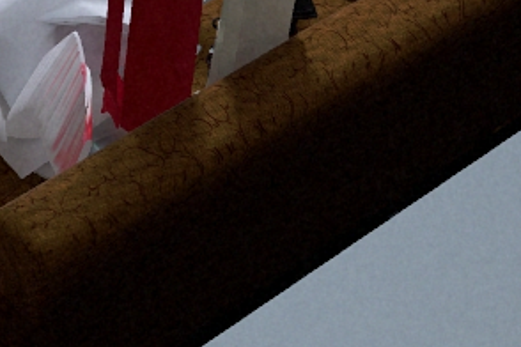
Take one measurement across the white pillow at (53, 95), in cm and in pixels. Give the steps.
Real size ~ 18.6 cm
Edge pixels: (28, 79), (91, 119)
Size in the image = sqrt((91 - 28)**2 + (119 - 79)**2) = 75 px
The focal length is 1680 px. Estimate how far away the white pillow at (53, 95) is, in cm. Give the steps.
Distance from the camera = focal length * real size / size in the image = 1680 * 18.6 / 75 = 416.6 cm
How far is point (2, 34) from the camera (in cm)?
427.9
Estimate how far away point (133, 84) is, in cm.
415.9
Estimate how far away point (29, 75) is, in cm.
423.0
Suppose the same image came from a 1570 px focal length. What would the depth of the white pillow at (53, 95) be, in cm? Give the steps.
Distance from the camera = focal length * real size / size in the image = 1570 * 18.6 / 75 = 389.4 cm
